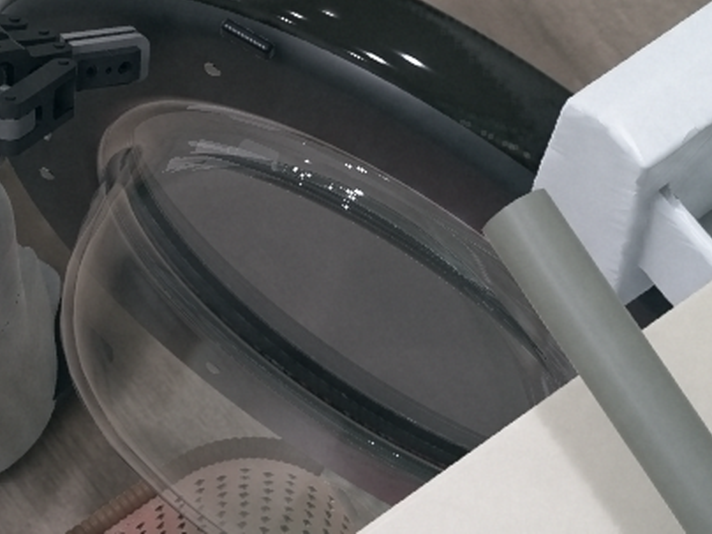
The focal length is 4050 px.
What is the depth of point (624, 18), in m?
2.52
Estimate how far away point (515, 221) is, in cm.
133.7
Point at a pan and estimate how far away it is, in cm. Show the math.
Location: (631, 404)
Endpoints: (595, 401), (660, 357)
Span in pixels = √((660 - 595)² + (401 - 357)²) = 78 px
Physical span ≈ 2.5 cm
Distance from the camera = focal length × physical span / span in pixels = 4050 × 2.5 / 78 = 129.8 cm
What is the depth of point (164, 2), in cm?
179.1
